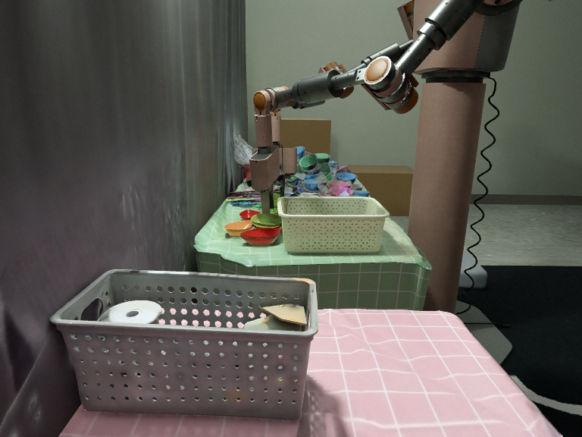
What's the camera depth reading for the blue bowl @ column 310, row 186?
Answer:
1519 mm
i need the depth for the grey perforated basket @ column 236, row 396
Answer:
469 mm
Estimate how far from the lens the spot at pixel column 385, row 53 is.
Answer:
1475 mm
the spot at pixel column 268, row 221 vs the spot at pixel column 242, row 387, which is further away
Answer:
the spot at pixel column 268, row 221
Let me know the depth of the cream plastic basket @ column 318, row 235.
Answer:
1002 mm
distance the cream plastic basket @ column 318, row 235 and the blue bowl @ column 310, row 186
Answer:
542 mm
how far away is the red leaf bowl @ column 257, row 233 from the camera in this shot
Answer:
1108 mm
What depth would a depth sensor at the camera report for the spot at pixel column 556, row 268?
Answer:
1946 mm
